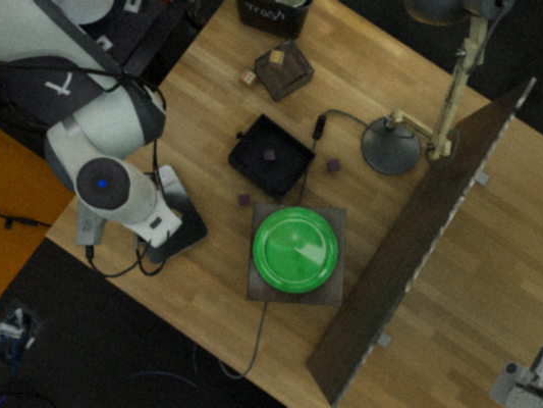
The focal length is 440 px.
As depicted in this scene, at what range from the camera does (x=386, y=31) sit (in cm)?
192.8

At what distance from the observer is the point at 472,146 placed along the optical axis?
90.6 cm

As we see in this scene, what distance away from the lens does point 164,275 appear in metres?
1.036

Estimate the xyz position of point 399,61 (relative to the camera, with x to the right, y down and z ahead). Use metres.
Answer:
(0.331, -0.367, 1.139)

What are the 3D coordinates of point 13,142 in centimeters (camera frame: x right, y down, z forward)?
(-104.9, -25.1, 178.1)

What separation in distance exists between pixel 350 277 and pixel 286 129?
0.397 meters

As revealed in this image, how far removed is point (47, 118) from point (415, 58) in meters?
0.923

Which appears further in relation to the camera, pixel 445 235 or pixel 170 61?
pixel 170 61

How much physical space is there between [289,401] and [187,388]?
807 millimetres

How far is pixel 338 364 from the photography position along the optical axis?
825 millimetres

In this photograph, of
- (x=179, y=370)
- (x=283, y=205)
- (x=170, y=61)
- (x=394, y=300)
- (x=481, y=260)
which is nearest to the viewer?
(x=394, y=300)

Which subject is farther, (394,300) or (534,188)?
(534,188)

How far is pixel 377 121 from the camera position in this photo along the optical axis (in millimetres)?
1105

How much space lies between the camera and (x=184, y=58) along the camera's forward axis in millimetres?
1111

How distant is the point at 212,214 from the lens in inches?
41.78

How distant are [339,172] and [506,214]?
42.8cm

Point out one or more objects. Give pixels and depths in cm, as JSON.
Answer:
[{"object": "dark textured box", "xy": [287, 83], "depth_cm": 105.2}, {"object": "green plate", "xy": [282, 248], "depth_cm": 90.6}, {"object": "desk lamp", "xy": [377, 150], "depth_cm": 109.3}, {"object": "small dark brown stool", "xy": [336, 220], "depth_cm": 92.7}, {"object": "black open box", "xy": [241, 158], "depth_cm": 107.4}, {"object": "dark wooden board", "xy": [329, 375], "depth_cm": 83.2}]

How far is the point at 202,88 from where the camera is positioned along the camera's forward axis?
1.103 m
